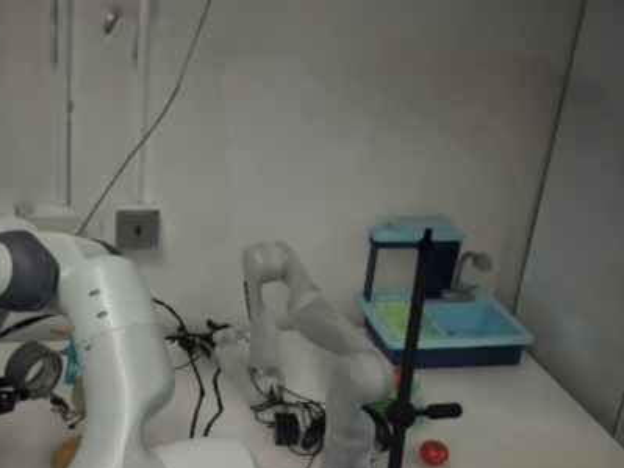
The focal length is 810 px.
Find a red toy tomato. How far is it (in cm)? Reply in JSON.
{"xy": [440, 453], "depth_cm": 173.0}
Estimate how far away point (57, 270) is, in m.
1.00
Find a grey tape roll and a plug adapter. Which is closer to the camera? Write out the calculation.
Grey tape roll: at (49, 368), depth: about 158.7 cm
Plug adapter: at (291, 420), depth: about 178.0 cm
Compare the depths: 158.7 < 178.0
Answer: grey tape roll
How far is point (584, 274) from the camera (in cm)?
204.3
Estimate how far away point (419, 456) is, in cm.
178.8
